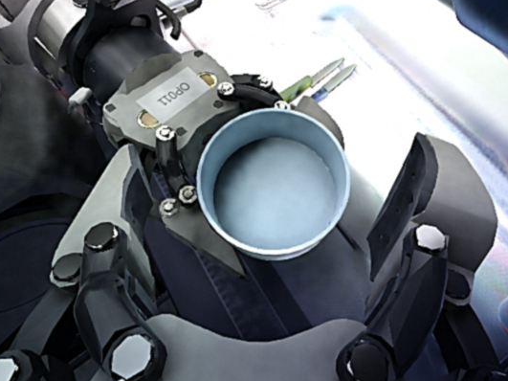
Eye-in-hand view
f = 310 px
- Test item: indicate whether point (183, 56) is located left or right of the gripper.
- Left
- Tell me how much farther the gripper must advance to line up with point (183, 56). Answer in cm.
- 7.9 cm
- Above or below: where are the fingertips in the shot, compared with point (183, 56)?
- Below
